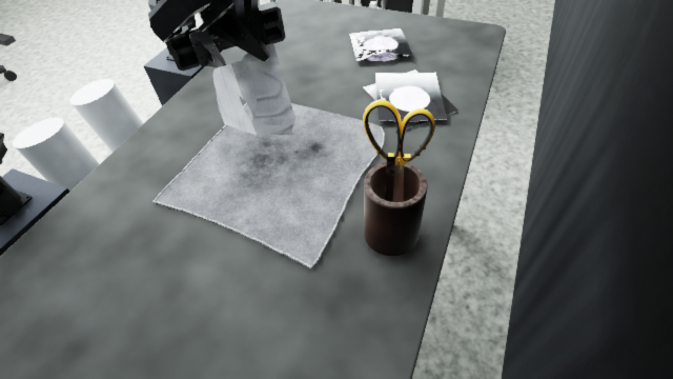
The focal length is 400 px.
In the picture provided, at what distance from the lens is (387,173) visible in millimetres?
521

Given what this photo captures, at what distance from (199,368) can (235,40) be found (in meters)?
0.391

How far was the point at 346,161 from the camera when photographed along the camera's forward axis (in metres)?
0.695

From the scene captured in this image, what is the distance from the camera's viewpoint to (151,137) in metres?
0.771

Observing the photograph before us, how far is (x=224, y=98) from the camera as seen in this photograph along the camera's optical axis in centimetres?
56.1

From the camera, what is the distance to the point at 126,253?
59.8 centimetres

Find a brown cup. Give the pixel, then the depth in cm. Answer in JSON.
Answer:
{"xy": [383, 233], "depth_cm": 52.9}

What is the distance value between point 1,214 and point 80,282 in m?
0.215

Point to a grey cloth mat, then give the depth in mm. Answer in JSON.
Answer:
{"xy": [246, 174], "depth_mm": 690}

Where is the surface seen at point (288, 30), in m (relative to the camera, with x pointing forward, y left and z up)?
(1.023, 0.123, 0.409)

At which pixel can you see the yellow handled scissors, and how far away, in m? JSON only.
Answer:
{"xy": [400, 163], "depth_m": 0.516}

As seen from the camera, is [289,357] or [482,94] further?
[482,94]

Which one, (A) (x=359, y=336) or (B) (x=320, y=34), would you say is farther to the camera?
(B) (x=320, y=34)

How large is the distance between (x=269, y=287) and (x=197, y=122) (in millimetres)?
408

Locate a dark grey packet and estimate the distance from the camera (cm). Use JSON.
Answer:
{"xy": [384, 51], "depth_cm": 88.6}

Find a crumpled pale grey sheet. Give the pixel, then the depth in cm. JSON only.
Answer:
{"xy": [266, 83], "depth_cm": 49.8}

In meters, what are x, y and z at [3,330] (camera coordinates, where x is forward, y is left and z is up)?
(0.528, 0.441, -0.186)

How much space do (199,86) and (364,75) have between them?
0.363m

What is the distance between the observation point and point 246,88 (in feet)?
1.685

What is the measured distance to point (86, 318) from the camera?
1.747 ft

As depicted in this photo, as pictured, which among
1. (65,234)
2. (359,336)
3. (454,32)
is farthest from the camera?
(454,32)

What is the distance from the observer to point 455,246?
1438 millimetres
